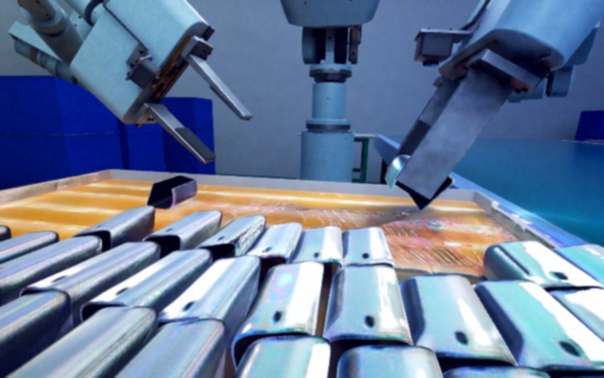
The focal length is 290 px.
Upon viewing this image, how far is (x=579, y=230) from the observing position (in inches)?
14.76

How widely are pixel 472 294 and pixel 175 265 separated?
16.8 centimetres

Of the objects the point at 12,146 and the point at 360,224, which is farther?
the point at 12,146

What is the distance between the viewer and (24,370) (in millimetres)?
106

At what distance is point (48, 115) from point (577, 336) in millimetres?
1862

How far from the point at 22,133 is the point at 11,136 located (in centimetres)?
7.6

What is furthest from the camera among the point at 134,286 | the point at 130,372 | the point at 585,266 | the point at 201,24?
the point at 201,24

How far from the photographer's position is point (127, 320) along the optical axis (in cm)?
12.8

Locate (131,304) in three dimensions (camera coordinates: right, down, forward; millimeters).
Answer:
(-81, 55, 140)

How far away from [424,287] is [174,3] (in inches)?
13.97

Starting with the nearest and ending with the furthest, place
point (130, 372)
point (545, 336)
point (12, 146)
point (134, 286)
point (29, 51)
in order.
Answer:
point (130, 372) < point (545, 336) < point (134, 286) < point (29, 51) < point (12, 146)

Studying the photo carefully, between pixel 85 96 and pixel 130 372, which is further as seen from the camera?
pixel 85 96

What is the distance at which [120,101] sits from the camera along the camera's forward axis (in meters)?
0.341

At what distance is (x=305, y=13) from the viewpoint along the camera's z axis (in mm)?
703

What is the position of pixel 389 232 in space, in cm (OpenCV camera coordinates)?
(9.8, 4.9, 33.0)

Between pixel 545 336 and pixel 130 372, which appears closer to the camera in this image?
pixel 130 372

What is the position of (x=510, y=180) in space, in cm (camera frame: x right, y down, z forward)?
(49.6, -2.1, 70.0)

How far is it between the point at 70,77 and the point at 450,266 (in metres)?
0.777

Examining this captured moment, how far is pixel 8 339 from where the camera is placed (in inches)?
4.78

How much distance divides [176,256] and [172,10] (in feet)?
0.870

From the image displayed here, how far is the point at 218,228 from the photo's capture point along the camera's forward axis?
0.932ft

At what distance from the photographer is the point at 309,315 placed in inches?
5.32

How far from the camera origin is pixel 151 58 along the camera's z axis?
32.4cm
